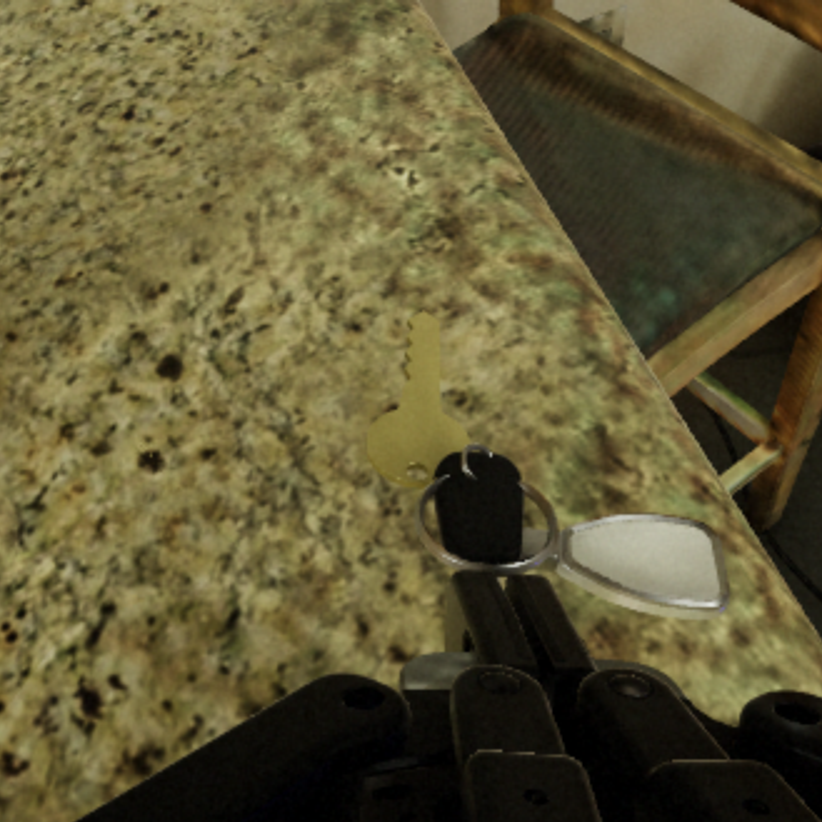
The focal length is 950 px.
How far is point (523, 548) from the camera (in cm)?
18.1
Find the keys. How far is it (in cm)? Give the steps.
Position in the image: (623, 558)
Edges: (397, 408), (671, 616)
Size in pixels = √((671 - 397)² + (616 - 408)²) = 344 px
Physical size ≈ 7.1 cm
Depth = focal length × physical size / size in pixels = 950 × 7.1 / 344 = 19.6 cm
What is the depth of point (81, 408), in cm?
35.9
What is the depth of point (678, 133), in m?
0.81
